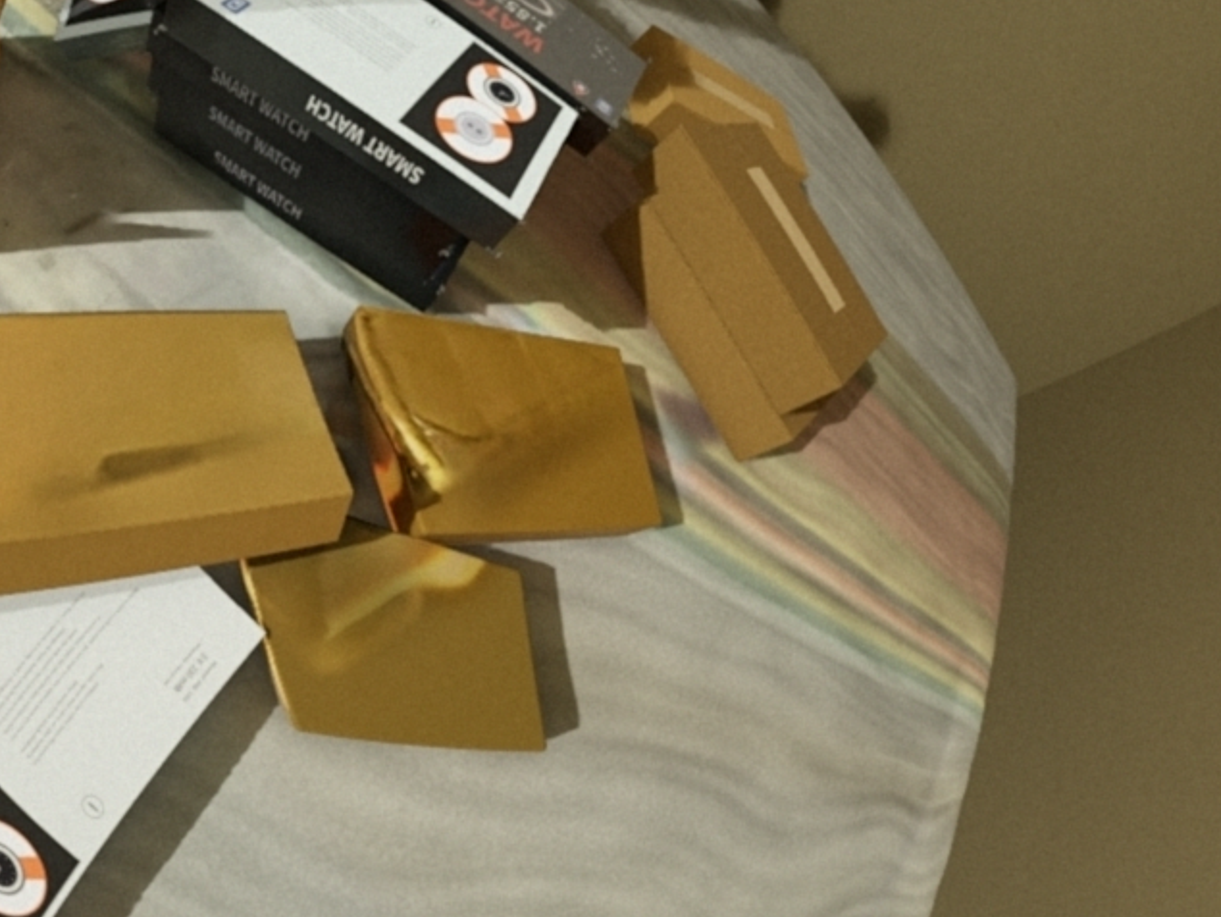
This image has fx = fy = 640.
the brown box @ (363, 642) range from camera - 23.2 cm
object length the brown cardboard box @ (817, 340) - 20.2 cm
farther target (the brown cardboard box @ (817, 340), the glossy golden-brown package @ (532, 442)) - The brown cardboard box
